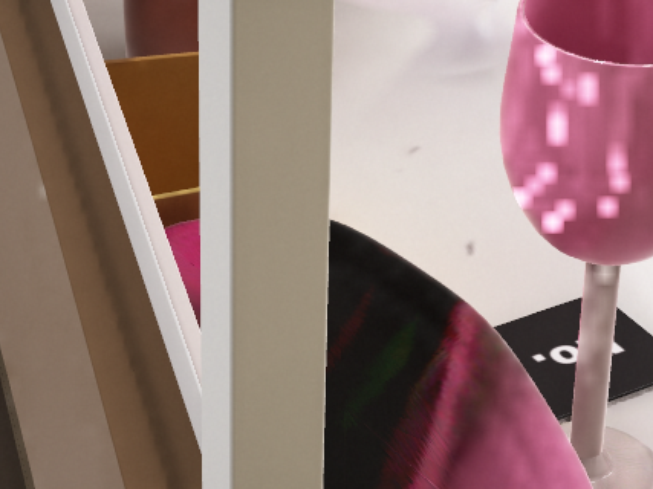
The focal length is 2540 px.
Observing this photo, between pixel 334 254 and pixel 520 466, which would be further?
pixel 334 254

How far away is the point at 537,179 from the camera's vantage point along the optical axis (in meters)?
0.63

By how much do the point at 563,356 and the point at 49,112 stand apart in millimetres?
204

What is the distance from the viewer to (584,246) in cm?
63.4

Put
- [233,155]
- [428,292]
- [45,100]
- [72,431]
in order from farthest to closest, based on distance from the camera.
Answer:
[428,292]
[45,100]
[72,431]
[233,155]

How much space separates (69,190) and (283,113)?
202 mm

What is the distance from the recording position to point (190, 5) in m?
0.84

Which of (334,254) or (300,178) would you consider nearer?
(300,178)

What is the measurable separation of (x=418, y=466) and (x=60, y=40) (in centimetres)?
14.0

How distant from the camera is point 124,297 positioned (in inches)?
21.32

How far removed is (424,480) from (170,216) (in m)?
0.14

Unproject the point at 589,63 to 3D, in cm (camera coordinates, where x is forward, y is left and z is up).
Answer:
(60.4, -6.3, 4.3)

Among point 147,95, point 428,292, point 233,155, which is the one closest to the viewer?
point 233,155

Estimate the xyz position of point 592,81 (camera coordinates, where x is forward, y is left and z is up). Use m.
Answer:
(0.605, -0.063, 0.039)

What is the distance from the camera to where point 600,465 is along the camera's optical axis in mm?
693

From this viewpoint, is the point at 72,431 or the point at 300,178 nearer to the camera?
the point at 300,178

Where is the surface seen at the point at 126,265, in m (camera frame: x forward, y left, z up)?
(0.552, 0.044, -0.004)

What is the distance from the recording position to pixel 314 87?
1.251 ft

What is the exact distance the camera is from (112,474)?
50.5cm

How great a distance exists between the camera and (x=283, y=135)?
385 mm

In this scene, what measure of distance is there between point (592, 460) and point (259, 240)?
1.035 feet

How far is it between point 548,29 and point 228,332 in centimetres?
26.6

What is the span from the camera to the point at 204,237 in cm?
41.6
